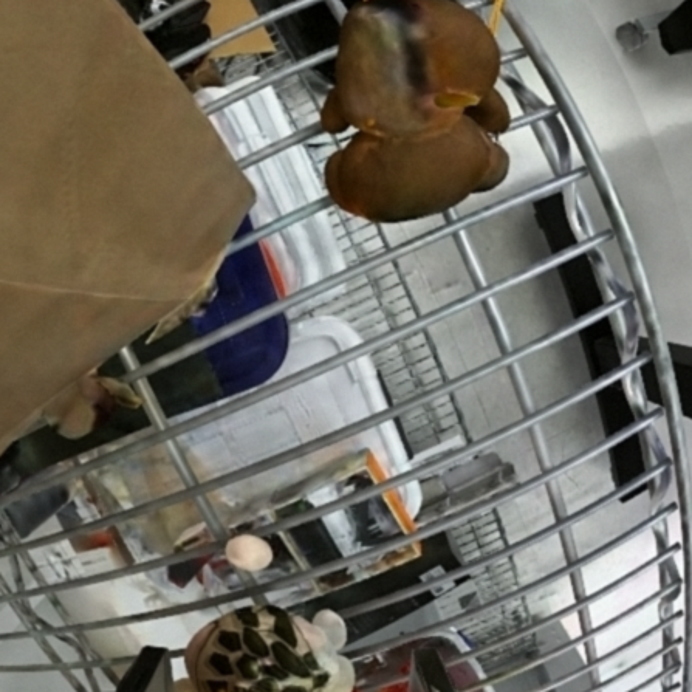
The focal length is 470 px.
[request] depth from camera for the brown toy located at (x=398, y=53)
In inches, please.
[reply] 3.3 in
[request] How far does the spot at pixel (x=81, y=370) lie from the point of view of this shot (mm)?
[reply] 120 mm
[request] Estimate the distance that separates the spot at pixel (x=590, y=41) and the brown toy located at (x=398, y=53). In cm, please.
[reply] 105.1 cm
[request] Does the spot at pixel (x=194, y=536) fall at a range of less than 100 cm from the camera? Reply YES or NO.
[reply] YES
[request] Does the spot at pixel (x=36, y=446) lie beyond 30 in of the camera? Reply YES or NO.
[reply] NO
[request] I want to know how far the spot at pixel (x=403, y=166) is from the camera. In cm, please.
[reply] 9.7 cm
